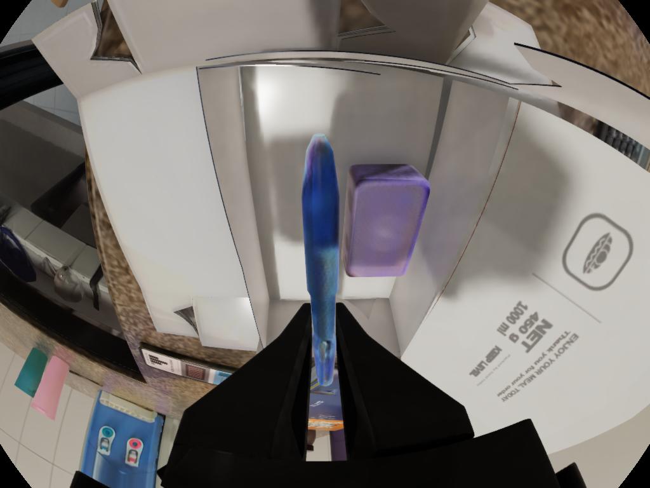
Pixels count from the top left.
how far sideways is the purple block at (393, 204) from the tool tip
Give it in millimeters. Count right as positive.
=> 37
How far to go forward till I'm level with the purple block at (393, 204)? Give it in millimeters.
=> 41
